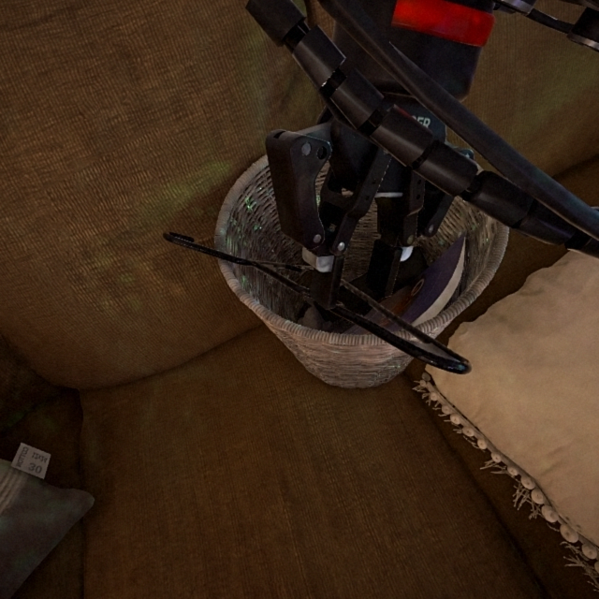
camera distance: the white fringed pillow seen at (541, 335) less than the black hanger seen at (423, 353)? Nope.
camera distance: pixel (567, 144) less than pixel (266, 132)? Nope.
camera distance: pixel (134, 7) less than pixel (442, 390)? Yep.
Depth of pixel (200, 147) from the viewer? 40.3 centimetres.
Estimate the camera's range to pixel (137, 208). 40.5 centimetres.
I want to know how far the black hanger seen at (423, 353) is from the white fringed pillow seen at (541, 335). 31.8 centimetres.
